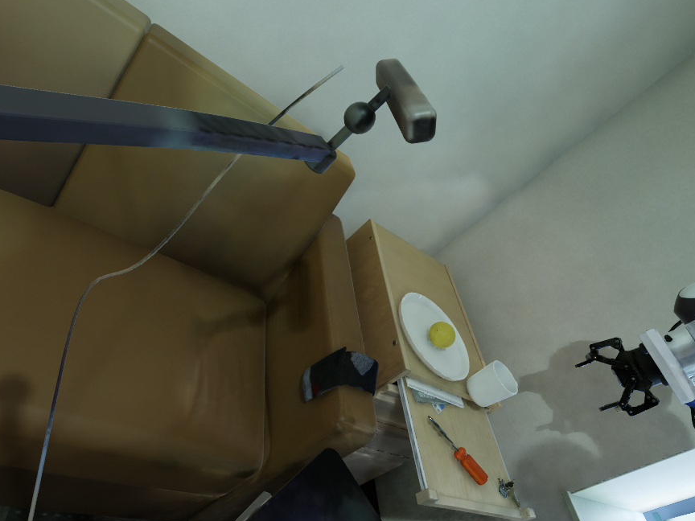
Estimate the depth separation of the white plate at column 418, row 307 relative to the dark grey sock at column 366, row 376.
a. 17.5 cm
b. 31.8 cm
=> b.
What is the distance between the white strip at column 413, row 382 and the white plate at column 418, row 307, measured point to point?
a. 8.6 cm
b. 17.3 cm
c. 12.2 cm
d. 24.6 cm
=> d.
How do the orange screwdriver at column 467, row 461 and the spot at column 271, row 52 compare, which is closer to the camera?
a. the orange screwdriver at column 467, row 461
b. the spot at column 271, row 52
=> a.
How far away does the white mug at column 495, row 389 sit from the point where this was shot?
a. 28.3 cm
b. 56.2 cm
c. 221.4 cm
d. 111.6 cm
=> d.
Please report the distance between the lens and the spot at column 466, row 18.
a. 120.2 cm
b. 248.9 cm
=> a.
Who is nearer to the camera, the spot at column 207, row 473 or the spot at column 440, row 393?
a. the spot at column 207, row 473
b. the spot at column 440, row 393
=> a.
